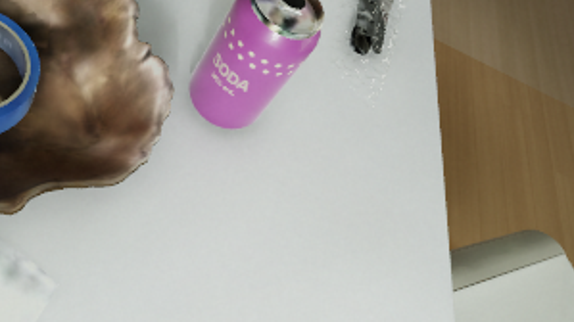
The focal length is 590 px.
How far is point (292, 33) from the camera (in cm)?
38.3
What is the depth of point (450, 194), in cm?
158.2
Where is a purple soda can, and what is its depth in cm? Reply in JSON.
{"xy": [269, 33], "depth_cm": 38.5}
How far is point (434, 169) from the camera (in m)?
0.54
